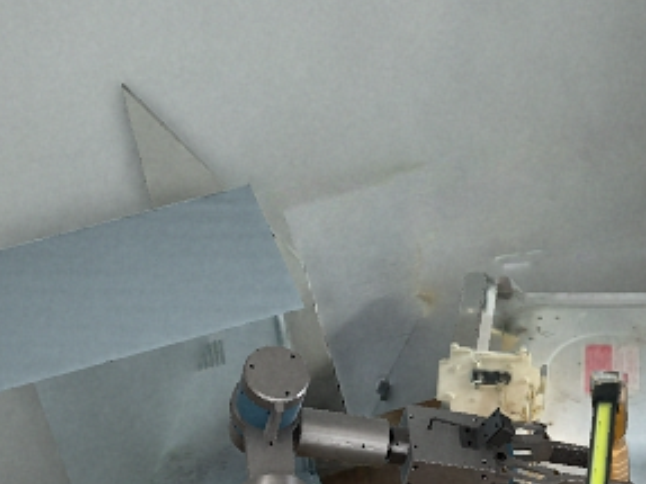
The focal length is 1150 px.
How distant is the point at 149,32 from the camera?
1.410m

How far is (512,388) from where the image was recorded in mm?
1270

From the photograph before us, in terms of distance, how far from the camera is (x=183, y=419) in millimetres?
1582

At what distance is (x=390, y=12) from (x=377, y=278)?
1.295 feet

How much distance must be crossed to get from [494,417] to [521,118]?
621 mm

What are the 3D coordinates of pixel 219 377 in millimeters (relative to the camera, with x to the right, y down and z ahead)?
(-141, 184, 1563)

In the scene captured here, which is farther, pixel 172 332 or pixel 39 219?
pixel 39 219

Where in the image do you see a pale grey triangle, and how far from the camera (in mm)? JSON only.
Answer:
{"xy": [183, 176], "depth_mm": 1475}

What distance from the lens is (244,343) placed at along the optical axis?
1.546 m

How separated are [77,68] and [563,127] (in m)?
0.673

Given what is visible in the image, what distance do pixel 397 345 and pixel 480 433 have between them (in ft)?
2.117

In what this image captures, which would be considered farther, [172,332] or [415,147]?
[415,147]

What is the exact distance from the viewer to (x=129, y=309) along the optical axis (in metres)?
1.236

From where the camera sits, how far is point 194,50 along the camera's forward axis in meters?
1.435

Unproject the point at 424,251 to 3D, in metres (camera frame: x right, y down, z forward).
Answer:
(0.147, 0.013, 1.670)

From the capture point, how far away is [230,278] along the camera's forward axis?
1.259 meters

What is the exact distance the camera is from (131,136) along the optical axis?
4.817ft
